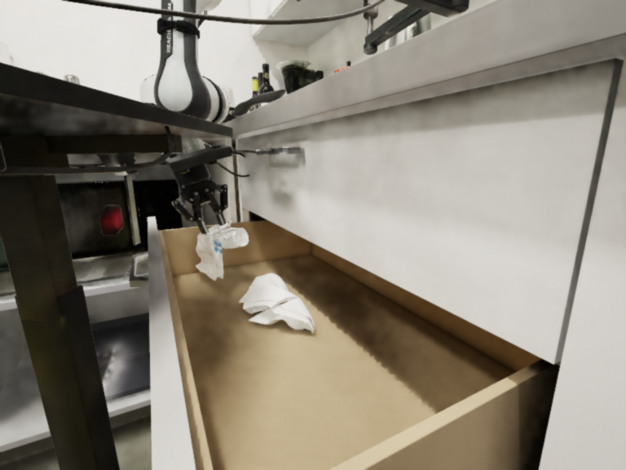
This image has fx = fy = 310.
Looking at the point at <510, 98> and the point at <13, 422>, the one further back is the point at <13, 422>.
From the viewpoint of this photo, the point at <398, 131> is 32.2 centimetres away.
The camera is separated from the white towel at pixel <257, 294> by 62.7 centimetres.
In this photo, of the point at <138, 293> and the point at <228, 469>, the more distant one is the point at <138, 293>.
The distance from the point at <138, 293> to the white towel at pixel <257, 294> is 106.7 centimetres.
